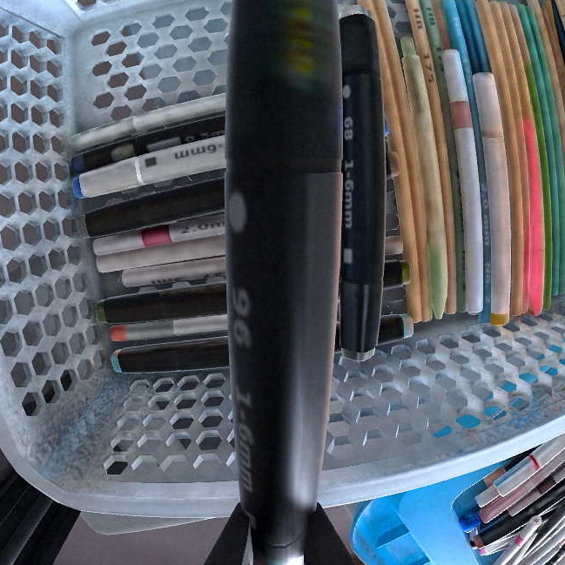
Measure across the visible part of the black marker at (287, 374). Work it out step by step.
True span: about 1.7 cm
Opposite edges: (229, 374), (332, 374)
Span in the image = 332 - 229 = 103 px
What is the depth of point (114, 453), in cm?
13.6
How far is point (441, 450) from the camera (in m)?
0.121
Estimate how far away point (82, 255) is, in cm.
17.1
